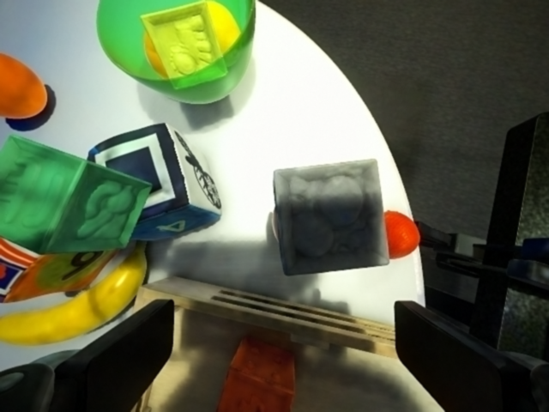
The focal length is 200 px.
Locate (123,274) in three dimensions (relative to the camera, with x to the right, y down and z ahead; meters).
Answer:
(-0.150, 0.068, 0.202)

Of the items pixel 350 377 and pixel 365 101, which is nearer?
pixel 350 377

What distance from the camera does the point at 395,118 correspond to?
4.368 ft

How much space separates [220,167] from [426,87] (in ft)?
5.62

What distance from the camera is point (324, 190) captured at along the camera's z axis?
10.4 cm

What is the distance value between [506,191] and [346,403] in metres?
0.32

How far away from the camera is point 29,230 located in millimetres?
108

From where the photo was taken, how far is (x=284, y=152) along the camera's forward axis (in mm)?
238

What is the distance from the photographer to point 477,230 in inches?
46.75

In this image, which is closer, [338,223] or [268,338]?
[338,223]

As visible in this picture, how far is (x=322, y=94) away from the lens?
0.24 metres

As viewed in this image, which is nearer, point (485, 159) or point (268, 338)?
point (268, 338)

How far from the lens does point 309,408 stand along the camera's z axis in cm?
19.3

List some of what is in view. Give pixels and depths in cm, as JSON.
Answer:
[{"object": "grey toy block", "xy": [312, 210], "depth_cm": 10.5}, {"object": "patterned blue toy block", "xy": [183, 185], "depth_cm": 15.9}, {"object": "yellow banana", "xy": [60, 330], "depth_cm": 19.1}, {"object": "green toy block", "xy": [38, 185], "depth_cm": 11.2}]

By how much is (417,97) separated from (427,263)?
1070 millimetres

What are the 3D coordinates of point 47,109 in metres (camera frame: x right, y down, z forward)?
(-0.309, -0.132, 0.276)

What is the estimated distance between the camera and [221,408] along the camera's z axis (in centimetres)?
15.3

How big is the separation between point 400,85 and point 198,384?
1.78 m
